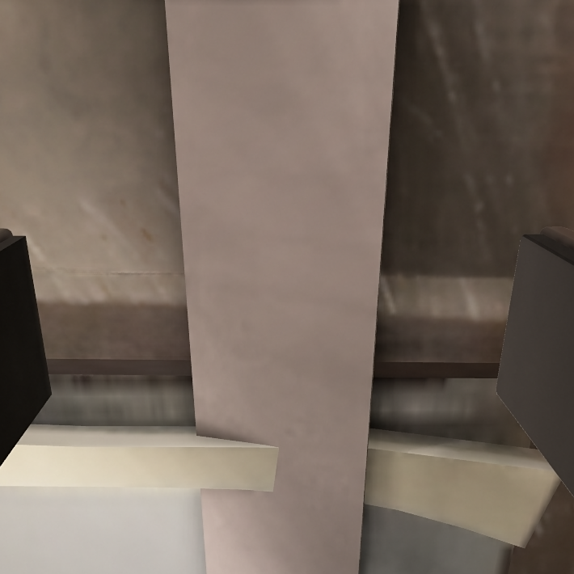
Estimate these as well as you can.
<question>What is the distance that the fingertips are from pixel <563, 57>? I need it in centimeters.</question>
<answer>11.0 centimeters</answer>
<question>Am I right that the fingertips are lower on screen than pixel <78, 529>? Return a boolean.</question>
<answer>false</answer>
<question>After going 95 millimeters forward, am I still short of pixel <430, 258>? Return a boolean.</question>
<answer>false</answer>
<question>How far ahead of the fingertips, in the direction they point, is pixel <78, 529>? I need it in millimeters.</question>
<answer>54 millimeters</answer>
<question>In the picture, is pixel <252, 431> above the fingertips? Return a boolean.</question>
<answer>false</answer>
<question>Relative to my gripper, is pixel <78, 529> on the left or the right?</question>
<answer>left</answer>
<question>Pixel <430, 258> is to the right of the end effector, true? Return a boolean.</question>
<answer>true</answer>
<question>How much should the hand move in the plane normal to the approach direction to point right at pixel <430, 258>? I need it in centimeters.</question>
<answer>right by 4.5 centimeters, down by 1.0 centimeters</answer>
